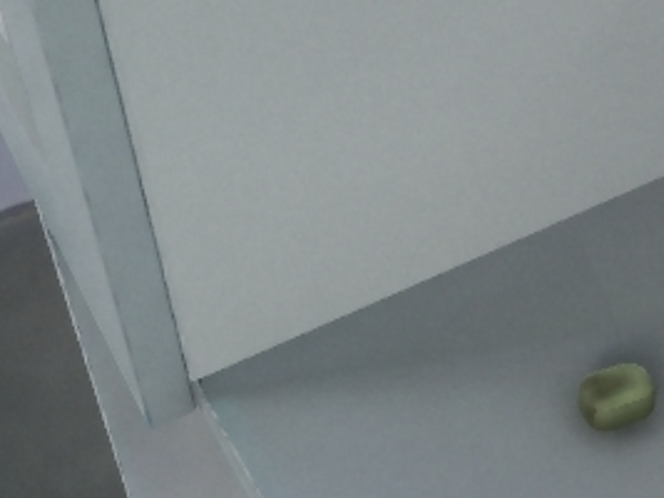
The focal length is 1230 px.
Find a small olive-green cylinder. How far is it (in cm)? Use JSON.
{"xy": [620, 392], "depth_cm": 35.7}
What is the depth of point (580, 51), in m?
0.397
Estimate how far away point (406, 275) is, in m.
0.409
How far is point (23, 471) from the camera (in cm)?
153.0
